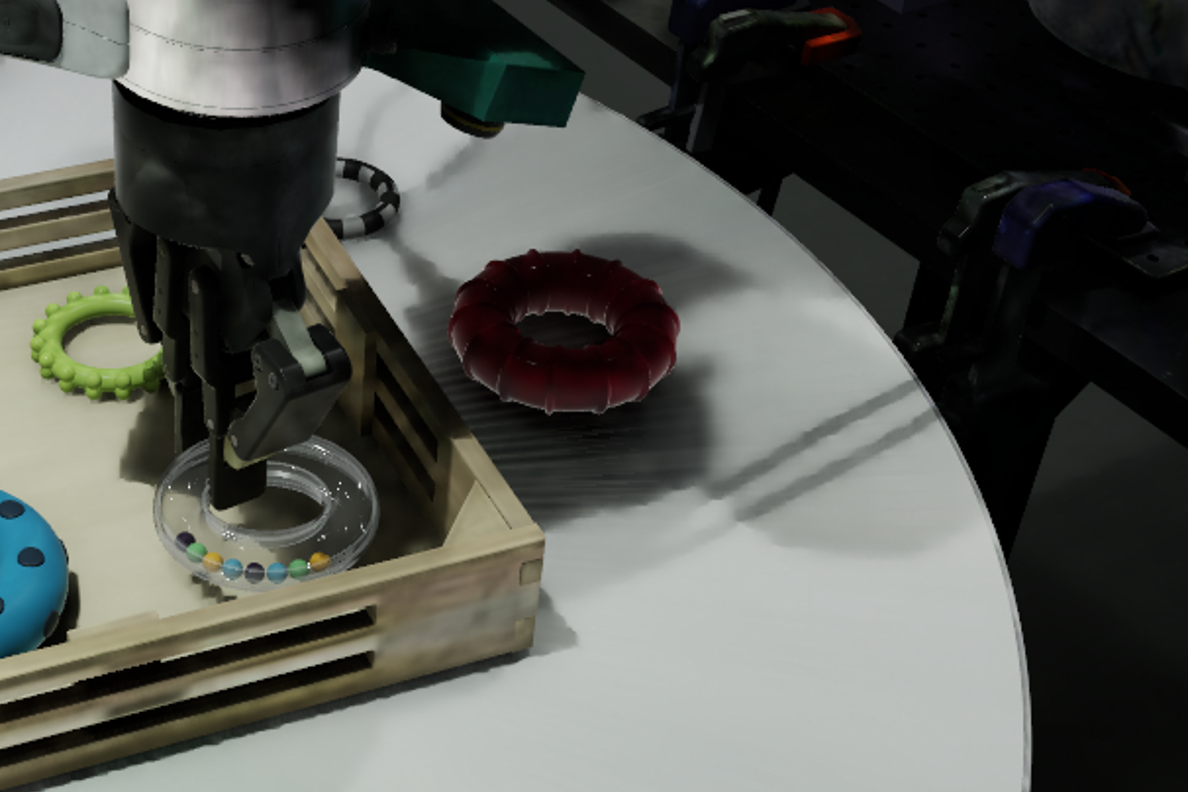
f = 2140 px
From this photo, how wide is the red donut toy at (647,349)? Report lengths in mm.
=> 96 millimetres
